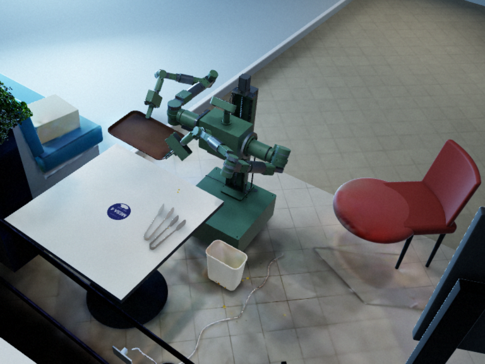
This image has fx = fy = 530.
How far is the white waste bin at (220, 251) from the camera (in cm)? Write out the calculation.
Physical size ≈ 26.1 cm
Edges: (206, 255), (242, 274)
Size in pixels = √((242 − 206)² + (274 − 255)²) = 41 px
Depth = focal length × physical size / size in pixels = 530 × 26.1 / 41 = 337.4 cm
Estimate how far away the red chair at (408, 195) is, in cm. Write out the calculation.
Physical size ≈ 83.3 cm
Edges: (372, 241), (452, 140)
Size in pixels = √((452 − 372)² + (241 − 140)²) = 129 px
Depth = focal length × physical size / size in pixels = 530 × 83.3 / 129 = 342.2 cm
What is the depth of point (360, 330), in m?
3.194
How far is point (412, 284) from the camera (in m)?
3.484
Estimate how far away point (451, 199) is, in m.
3.282
